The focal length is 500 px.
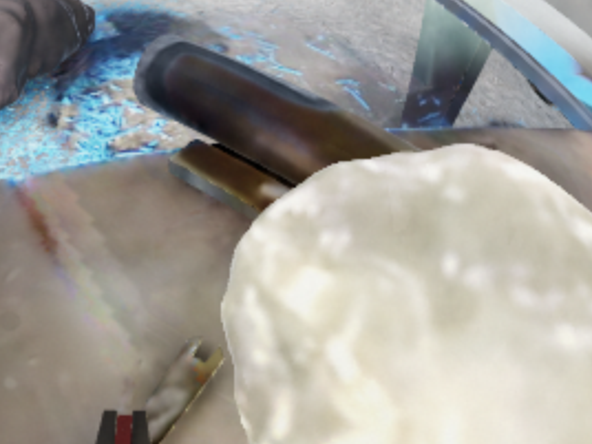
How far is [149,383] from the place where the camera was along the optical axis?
0.570 feet

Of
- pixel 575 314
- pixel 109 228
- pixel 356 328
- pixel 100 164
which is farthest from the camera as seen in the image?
pixel 100 164

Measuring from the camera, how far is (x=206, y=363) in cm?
18.0

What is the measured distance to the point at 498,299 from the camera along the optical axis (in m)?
0.093

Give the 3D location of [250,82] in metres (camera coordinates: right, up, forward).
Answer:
(-0.020, 0.070, 0.244)

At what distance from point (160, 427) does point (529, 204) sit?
0.137 meters

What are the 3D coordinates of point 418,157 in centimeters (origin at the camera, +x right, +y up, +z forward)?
(3.1, 1.6, 12.1)

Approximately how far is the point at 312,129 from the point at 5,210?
15.4 centimetres

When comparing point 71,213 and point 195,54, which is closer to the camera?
point 71,213

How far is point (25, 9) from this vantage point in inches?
48.31

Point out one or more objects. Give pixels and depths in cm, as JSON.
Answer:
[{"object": "flat brownish bar", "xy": [204, 171], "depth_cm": 24.5}, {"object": "small spanner", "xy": [184, 381], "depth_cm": 17.3}, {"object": "dark metal tube", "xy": [252, 109], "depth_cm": 24.0}]

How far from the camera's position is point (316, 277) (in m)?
0.117

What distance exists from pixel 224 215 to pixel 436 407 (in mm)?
169

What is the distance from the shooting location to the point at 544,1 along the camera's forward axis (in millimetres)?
1041

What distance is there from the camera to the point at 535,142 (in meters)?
0.380

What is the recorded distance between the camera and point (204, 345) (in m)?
0.191

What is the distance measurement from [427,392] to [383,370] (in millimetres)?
11

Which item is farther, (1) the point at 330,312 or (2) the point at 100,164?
(2) the point at 100,164
